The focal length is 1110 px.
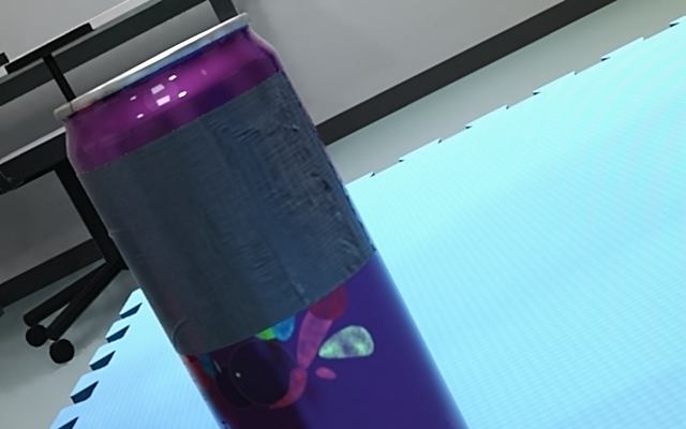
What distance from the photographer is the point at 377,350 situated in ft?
0.878

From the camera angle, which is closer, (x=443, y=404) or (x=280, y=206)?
(x=280, y=206)

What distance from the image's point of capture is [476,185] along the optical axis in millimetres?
659

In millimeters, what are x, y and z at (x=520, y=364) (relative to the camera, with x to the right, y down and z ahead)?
(61, 51, 379)

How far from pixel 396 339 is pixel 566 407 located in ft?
0.279

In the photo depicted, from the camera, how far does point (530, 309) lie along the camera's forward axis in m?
0.423

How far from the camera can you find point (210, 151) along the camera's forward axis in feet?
0.822

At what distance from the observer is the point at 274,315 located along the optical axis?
258 millimetres

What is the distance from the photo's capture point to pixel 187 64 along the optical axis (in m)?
0.251

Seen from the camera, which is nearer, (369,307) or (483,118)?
(369,307)

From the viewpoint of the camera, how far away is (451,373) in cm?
40.1

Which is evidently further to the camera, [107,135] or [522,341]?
[522,341]

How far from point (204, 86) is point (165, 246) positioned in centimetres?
3.8

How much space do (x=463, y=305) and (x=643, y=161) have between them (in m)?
0.135

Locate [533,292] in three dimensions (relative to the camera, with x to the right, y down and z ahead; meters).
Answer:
(0.075, 0.031, 0.439)

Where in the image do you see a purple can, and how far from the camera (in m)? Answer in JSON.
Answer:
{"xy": [226, 159], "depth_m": 0.252}

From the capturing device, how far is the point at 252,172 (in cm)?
25.4
